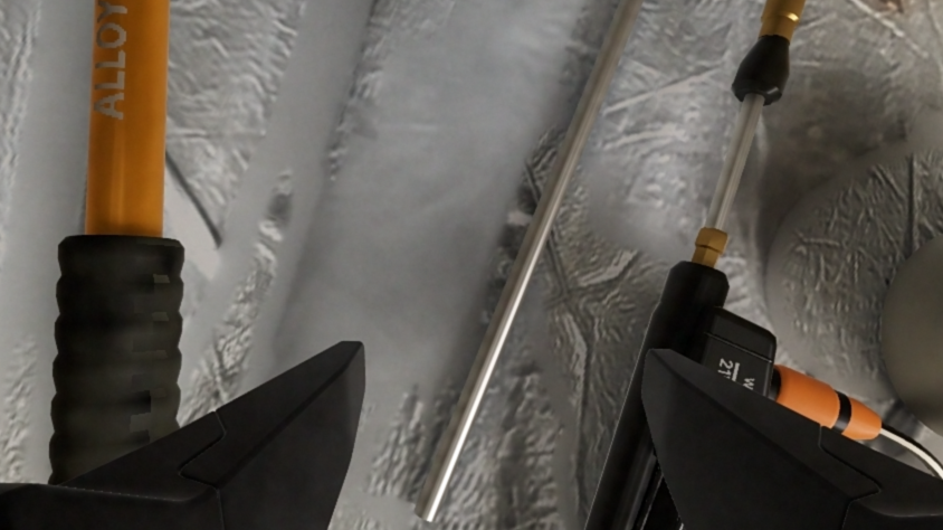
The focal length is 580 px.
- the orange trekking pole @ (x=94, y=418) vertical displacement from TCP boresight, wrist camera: 19 millimeters down
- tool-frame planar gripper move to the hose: 217 millimeters right / 131 millimeters down
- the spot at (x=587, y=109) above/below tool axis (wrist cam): 33 millimeters up
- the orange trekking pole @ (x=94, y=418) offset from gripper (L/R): 90 millimeters left
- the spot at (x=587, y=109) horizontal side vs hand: right
